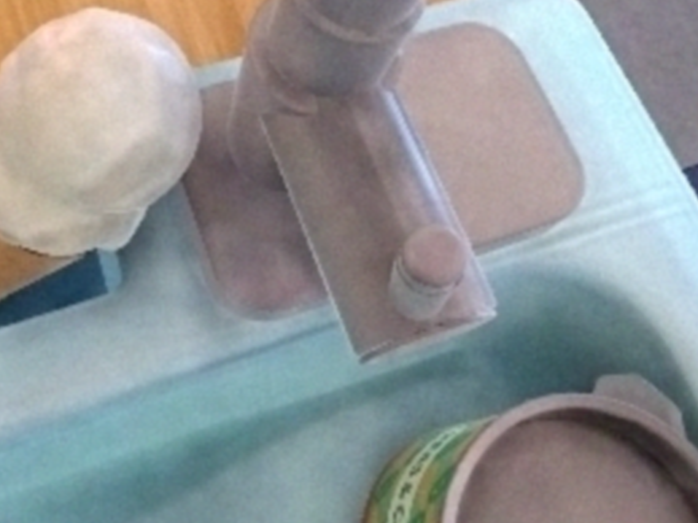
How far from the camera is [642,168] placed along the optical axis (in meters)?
0.217

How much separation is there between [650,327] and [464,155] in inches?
2.29

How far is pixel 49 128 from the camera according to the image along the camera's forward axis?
12.9 centimetres

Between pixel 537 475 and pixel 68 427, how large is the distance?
98mm

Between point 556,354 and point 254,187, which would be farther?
point 556,354

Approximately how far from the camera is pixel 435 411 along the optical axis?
0.243 m

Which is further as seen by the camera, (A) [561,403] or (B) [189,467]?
(B) [189,467]

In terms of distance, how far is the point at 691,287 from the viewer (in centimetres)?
21.0

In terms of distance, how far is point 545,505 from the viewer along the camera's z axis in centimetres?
19.2

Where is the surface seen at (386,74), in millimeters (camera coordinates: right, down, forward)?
(6, -32, 146)

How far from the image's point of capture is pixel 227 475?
0.221 meters

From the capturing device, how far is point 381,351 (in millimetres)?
136

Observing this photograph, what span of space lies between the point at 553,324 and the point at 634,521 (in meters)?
0.048

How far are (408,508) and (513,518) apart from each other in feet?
0.073

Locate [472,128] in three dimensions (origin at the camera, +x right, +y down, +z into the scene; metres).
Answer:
(0.027, -0.030, 0.193)

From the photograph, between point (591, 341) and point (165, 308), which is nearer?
point (165, 308)

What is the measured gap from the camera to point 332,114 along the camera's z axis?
14.0cm
